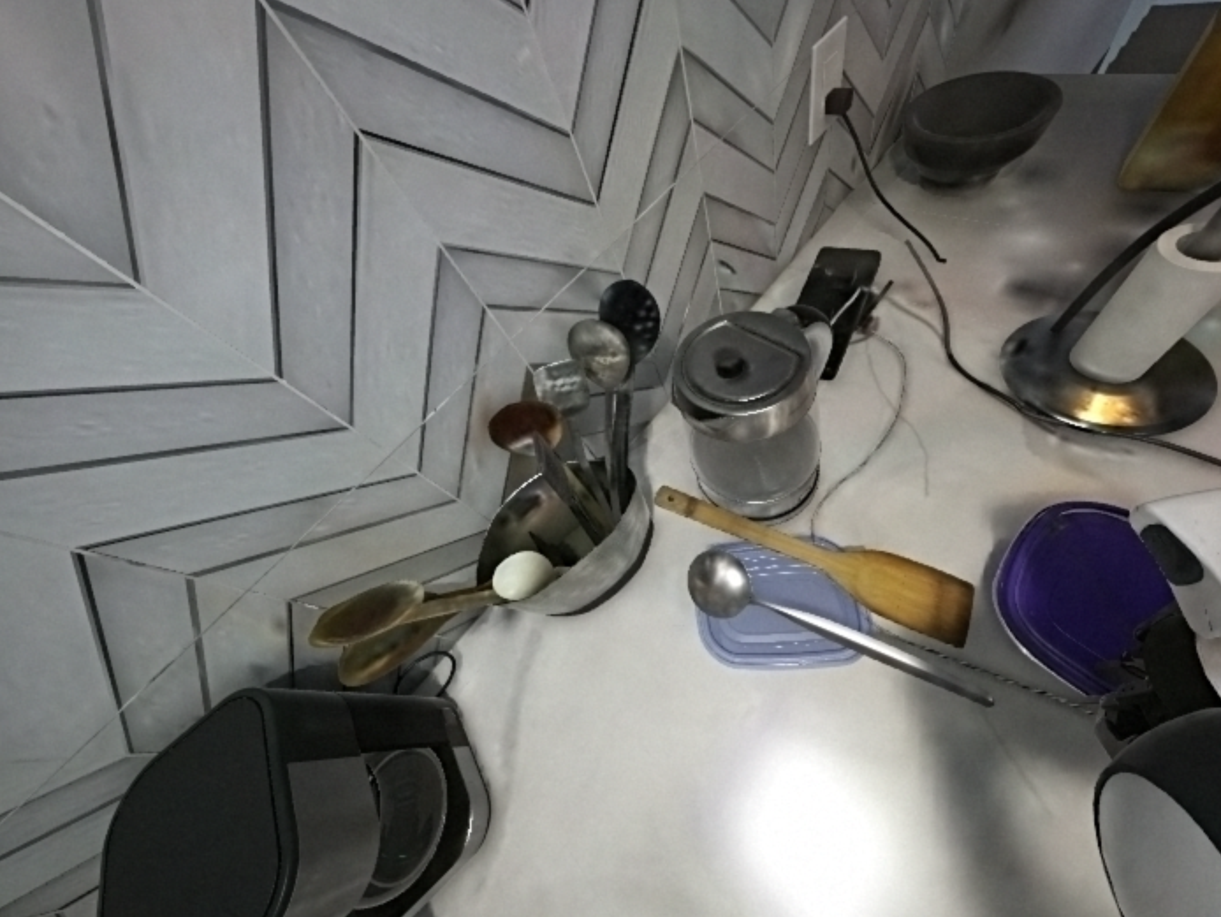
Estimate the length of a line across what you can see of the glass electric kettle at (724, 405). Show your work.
Real size ≈ 14.5 cm
Edge pixels: (670, 399), (819, 416)
Size in pixels = √((819 − 670)² + (416 − 399)²) = 150 px
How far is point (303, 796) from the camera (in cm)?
31.2
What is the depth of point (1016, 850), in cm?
35.3
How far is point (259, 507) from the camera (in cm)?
33.5
